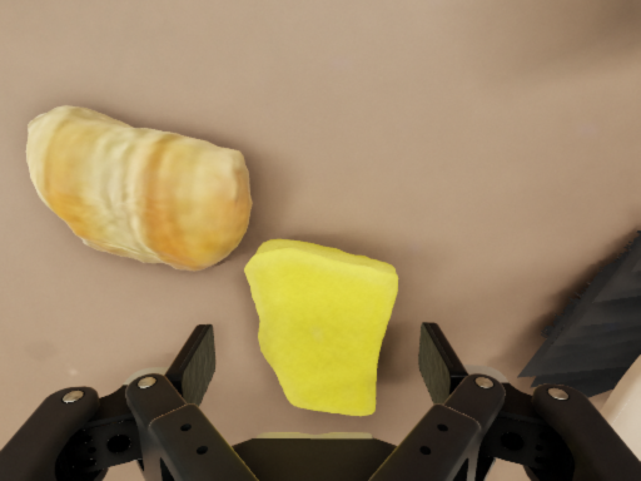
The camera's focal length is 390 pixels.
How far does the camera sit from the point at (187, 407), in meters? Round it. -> Approximately 0.10 m
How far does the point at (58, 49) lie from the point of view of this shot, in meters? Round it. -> Approximately 0.16 m
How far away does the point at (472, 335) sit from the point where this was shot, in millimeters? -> Approximately 188 mm
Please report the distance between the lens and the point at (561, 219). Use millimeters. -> Approximately 171 mm
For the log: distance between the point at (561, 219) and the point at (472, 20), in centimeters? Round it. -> Approximately 9 cm
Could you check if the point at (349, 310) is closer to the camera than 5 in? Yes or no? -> No
